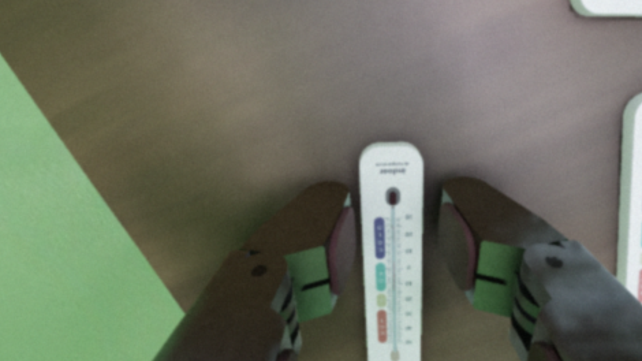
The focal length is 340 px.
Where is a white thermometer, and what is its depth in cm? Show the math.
Location: (398, 182)
Endpoints: (363, 261), (422, 261)
Apparent size = 422 - 363 = 59 px
Physical size ≈ 3.1 cm
Depth = focal length · physical size / apparent size = 340 · 3.1 / 59 = 17.9 cm
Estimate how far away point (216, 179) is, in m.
0.171
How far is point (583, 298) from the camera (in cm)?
9.1
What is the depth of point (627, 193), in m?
0.168
